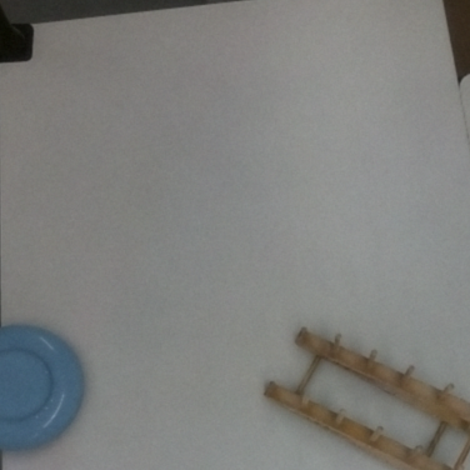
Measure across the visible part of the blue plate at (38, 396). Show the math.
Physical size ~ 19.5 cm
Edge pixels: (17, 324), (17, 451)
Size in pixels = 451 - 324 = 127 px
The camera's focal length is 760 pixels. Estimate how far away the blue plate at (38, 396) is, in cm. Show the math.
Depth = focal length * physical size / size in pixels = 760 * 19.5 / 127 = 116.7 cm
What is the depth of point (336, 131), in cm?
130.6
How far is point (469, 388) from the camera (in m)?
1.188
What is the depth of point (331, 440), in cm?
117.1
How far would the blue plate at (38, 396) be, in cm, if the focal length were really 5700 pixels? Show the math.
Depth = focal length * physical size / size in pixels = 5700 * 19.5 / 127 = 875.2 cm
